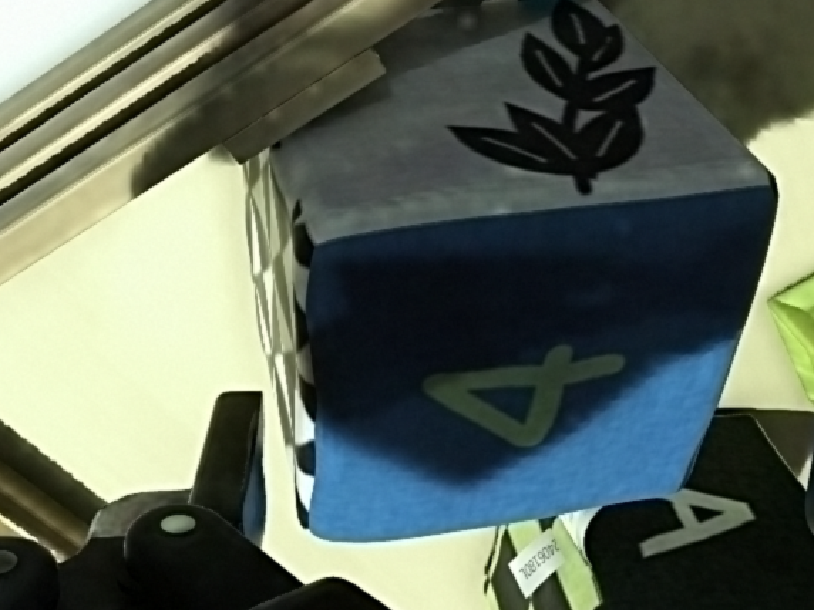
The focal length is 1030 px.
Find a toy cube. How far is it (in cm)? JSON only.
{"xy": [525, 233], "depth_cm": 15.9}
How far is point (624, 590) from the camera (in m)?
0.260
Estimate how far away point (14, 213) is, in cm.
17.9
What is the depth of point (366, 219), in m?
0.156
